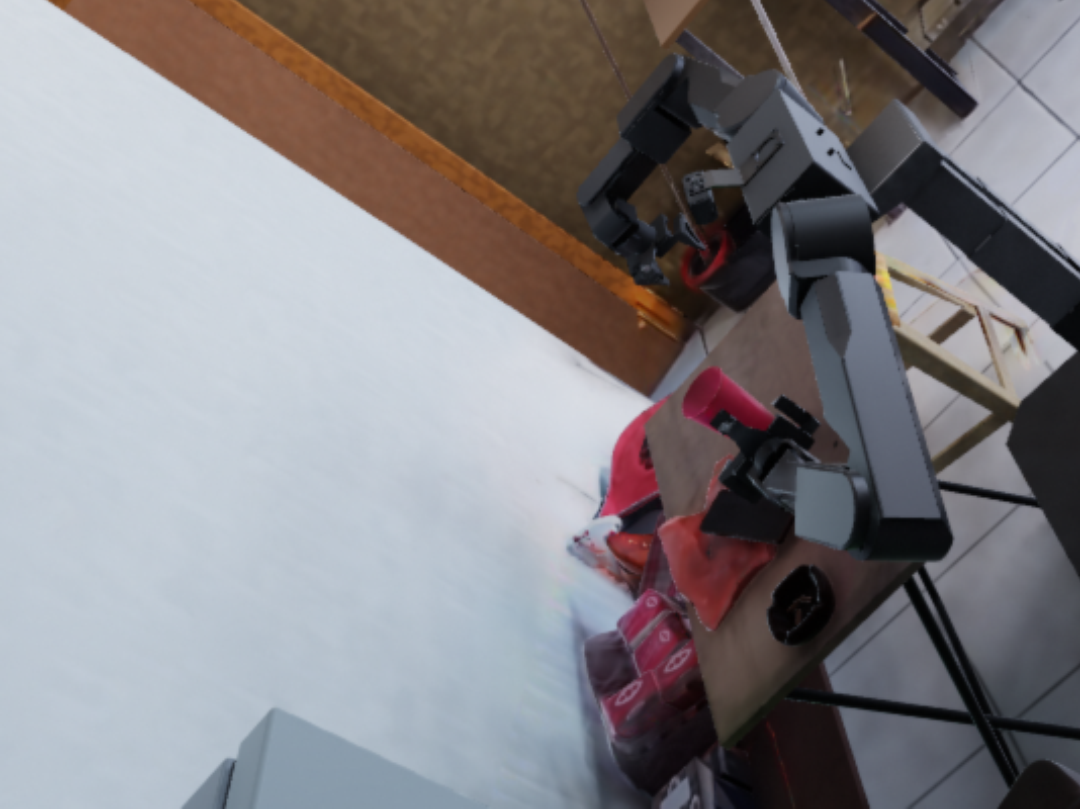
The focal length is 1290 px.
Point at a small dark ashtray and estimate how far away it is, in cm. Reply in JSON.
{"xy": [826, 599], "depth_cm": 163.7}
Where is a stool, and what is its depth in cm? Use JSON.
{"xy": [955, 369], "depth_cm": 247.4}
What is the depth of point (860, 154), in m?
1.754
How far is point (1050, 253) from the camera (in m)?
1.747
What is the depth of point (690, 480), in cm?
213.0
